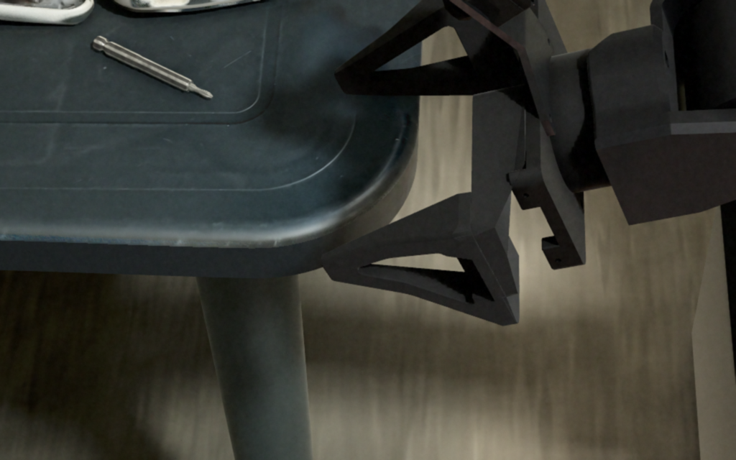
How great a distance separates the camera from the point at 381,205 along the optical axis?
0.89 metres

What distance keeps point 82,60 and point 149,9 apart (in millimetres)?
44

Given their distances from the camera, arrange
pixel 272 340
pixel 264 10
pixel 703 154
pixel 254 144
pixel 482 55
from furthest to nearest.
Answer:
pixel 272 340 > pixel 264 10 > pixel 254 144 > pixel 482 55 > pixel 703 154

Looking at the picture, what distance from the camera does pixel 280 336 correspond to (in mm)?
1068

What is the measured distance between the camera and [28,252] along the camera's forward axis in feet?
2.89

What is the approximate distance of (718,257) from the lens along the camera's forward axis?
1492 mm

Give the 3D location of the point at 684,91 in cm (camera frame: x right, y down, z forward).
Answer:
(13.0, -5.7, 73.0)

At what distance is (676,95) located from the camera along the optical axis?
706 millimetres

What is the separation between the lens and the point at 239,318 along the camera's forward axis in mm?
1043

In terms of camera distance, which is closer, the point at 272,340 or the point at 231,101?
the point at 231,101

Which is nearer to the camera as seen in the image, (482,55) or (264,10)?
(482,55)

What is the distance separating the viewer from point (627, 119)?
68.4 centimetres

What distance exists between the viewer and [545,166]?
2.257 ft

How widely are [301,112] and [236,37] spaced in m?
0.07

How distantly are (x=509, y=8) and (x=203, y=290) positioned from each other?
42.4 centimetres

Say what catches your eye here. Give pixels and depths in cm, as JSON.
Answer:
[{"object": "small silver screwdriver", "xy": [173, 76], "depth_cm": 92.0}]

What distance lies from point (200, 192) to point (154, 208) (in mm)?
24

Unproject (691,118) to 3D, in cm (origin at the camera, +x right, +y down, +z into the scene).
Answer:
(12.2, -4.2, 67.5)
